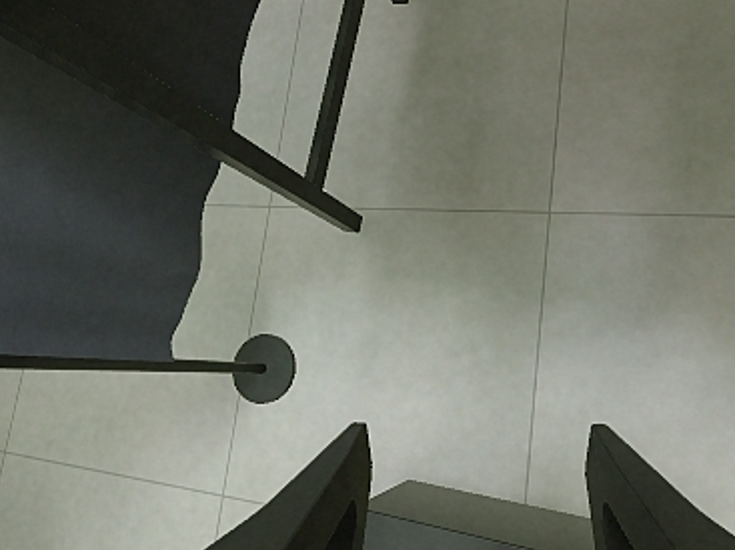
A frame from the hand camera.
**At what distance from the camera does the point at x=353, y=153 appear?**
112.6 cm

**How far is the point at x=727, y=163 to the point at x=353, y=153?**
71.6 cm

**Depth reading at the point at x=225, y=467?**
111.3 cm

**Compute the depth of the point at x=373, y=319 in camera coordinates.**
103.1 cm

**Distance, the point at x=373, y=319 to the point at x=225, y=467?**
42.7 cm

**The point at x=727, y=163: more than 60 cm from the lens or not? Reply YES or NO.**
YES

